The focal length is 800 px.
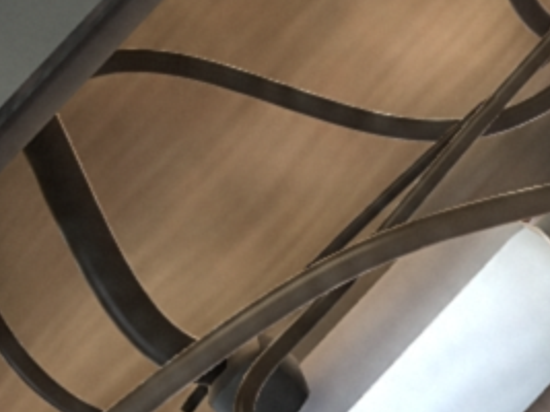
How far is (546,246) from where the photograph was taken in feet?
0.470

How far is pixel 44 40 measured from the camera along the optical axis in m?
0.069

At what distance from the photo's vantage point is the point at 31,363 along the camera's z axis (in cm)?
16.2

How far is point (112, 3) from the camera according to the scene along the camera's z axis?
0.232 ft

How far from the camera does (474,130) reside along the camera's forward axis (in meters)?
0.157

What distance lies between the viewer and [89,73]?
0.251ft

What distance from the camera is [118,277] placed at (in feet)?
0.521
